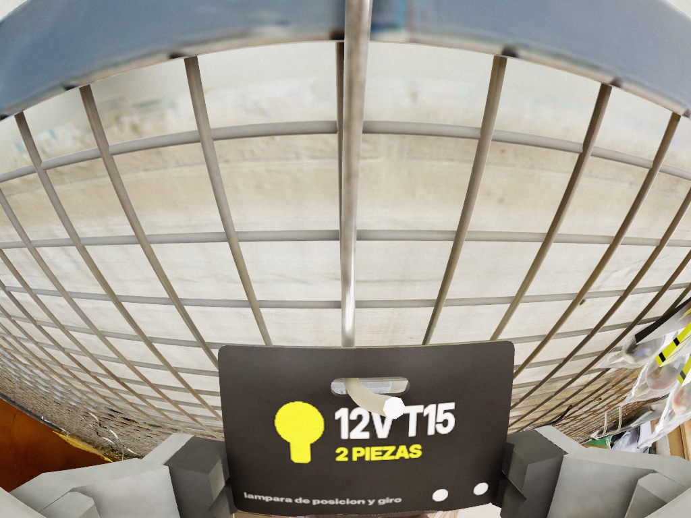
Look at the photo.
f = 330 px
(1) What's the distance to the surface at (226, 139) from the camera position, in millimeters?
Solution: 54 mm
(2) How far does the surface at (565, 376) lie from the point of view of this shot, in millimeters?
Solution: 141 mm
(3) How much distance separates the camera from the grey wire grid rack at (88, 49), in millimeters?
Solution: 33 mm
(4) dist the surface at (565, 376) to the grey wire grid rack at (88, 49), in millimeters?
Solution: 212 mm
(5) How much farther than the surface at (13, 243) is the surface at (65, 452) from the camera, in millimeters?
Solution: 656 mm
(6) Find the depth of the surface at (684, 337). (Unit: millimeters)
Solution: 74 mm
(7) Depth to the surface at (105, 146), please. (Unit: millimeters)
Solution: 51 mm
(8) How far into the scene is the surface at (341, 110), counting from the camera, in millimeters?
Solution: 49 mm
